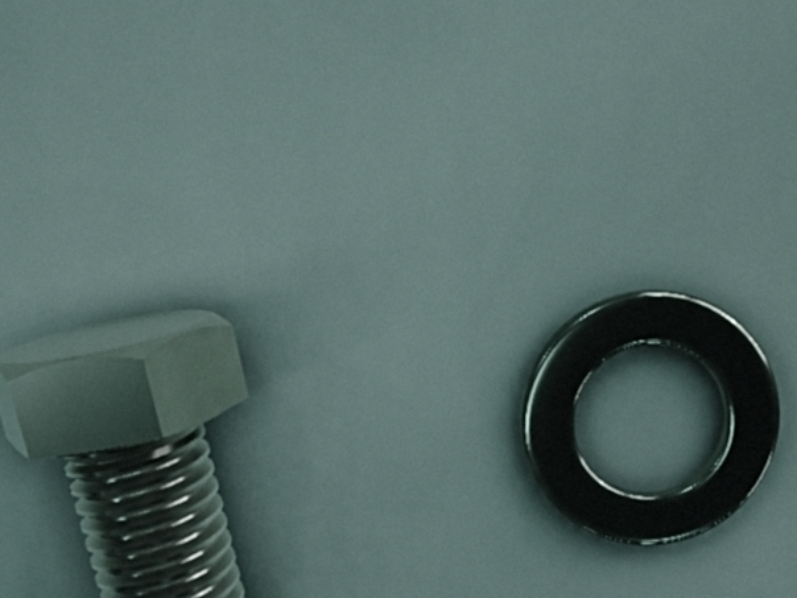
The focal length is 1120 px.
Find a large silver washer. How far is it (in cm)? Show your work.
Position in the image: (661, 523)
Edges: (519, 417), (779, 417)
Size in pixels = 779 - 519 = 260 px
Real size ≈ 3.5 cm
Distance from the camera = focal length × real size / size in pixels = 1120 × 3.5 / 260 = 15.1 cm
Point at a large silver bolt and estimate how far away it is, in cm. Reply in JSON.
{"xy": [176, 374], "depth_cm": 13.0}
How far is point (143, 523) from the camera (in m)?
0.14
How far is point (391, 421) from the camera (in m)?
0.16
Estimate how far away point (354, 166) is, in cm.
14.9
